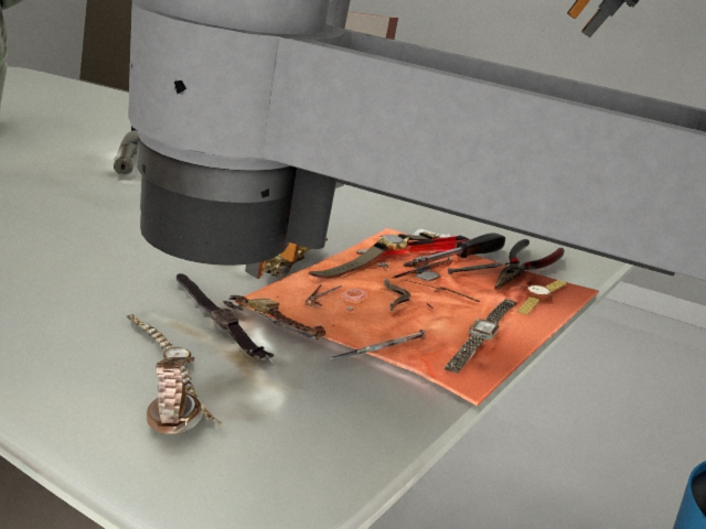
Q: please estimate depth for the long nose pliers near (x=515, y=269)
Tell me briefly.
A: Looks like 0.818 m.
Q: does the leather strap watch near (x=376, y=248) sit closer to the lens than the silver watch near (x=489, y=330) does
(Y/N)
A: N
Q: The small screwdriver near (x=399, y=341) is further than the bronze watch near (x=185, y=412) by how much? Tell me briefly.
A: By about 0.128 m.
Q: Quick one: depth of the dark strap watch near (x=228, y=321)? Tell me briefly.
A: That's 0.665 m.
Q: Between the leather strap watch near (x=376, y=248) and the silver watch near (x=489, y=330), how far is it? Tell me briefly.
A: approx 0.200 m
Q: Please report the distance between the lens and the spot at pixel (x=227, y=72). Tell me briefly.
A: Depth: 0.251 m.
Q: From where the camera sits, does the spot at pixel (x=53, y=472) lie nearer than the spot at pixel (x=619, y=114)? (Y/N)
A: N
